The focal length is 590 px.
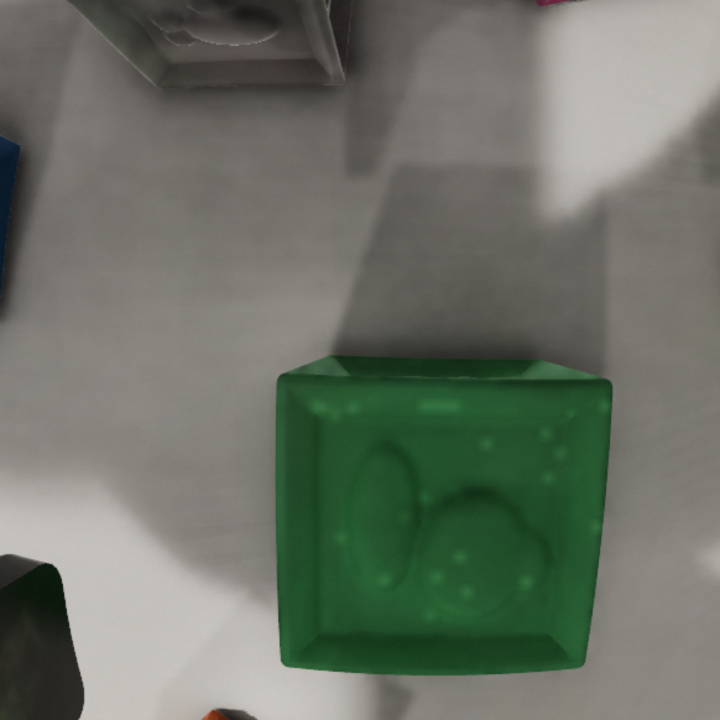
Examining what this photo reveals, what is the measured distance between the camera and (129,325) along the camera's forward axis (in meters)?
0.149

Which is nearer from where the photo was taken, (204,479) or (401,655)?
(401,655)

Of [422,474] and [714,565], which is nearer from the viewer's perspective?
[422,474]

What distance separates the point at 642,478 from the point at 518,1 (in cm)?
13.4

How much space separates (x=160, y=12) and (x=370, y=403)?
94 mm

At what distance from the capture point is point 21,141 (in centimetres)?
14.9

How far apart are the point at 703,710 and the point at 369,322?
0.537ft

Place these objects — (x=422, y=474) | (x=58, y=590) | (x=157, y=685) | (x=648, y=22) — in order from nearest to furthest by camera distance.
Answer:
(x=58, y=590), (x=422, y=474), (x=648, y=22), (x=157, y=685)

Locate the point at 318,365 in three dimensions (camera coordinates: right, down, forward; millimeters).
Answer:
(-8, 1, 117)

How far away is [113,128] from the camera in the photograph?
14.6 cm

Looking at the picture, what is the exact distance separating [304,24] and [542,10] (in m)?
0.069

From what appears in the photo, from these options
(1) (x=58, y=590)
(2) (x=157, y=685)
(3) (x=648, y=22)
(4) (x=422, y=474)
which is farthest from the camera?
(2) (x=157, y=685)

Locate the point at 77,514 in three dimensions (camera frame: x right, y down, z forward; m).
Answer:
(-0.082, 0.047, 0.155)

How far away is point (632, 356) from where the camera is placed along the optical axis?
0.139 m

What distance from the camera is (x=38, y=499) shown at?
15.6 cm

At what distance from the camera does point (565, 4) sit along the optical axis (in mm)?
133

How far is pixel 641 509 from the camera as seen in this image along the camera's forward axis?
14.1 cm

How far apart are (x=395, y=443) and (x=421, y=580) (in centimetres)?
2.5

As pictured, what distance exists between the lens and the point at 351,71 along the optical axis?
13.9 centimetres

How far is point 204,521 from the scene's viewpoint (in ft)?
0.497

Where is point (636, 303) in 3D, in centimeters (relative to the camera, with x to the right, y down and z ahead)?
(7.0, -1.3, 13.8)

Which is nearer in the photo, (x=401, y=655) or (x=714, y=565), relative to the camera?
(x=401, y=655)

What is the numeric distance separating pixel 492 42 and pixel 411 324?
7.8 cm
